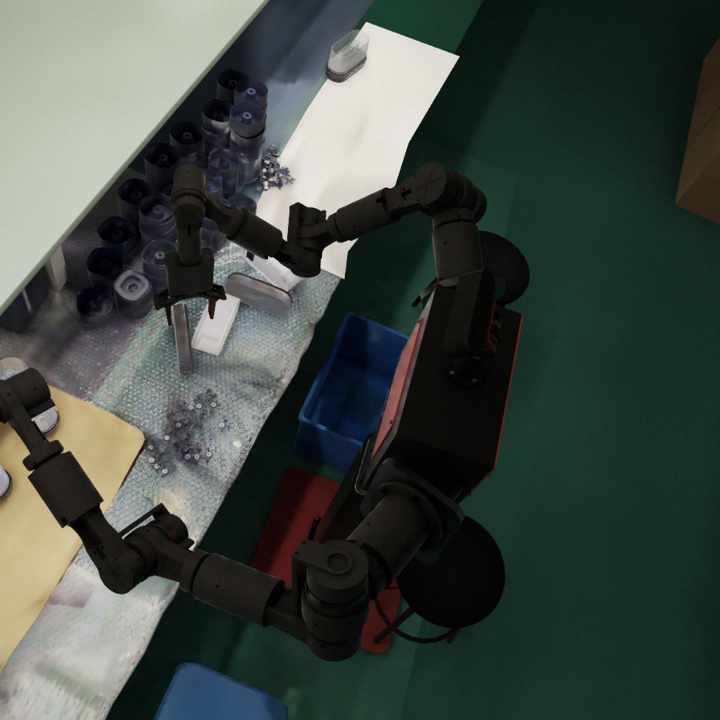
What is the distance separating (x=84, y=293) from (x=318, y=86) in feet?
3.45

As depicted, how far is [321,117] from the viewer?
7.267ft

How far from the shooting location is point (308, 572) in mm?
974

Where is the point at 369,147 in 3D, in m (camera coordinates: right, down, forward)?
(0.029, -0.649, 2.194)

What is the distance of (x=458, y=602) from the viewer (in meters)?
1.86

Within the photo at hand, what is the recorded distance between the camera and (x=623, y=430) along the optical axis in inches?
109.44

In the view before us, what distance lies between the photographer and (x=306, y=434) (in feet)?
7.60

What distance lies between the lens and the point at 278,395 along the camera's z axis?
172.2 cm

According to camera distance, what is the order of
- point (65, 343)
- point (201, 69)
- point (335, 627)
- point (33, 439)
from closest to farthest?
point (335, 627), point (33, 439), point (201, 69), point (65, 343)

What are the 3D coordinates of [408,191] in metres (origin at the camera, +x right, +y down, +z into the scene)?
(0.096, -0.338, 1.442)

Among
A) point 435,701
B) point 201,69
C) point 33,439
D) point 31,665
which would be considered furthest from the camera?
point 435,701

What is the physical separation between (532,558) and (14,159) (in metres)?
1.96

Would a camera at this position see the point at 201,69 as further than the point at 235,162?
No

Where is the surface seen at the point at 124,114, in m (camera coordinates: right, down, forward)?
(-0.455, -0.474, 1.388)

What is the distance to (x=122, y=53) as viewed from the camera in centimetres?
146.8

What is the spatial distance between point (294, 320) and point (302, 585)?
90.5cm

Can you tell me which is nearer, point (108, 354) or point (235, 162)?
point (108, 354)

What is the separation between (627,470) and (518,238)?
3.590 ft

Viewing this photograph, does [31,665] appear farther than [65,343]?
No

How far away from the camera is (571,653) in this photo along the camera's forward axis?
231.7cm

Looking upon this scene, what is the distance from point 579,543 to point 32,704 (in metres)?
1.81

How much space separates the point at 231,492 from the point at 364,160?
112.9cm

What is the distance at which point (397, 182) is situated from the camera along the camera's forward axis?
10.423ft
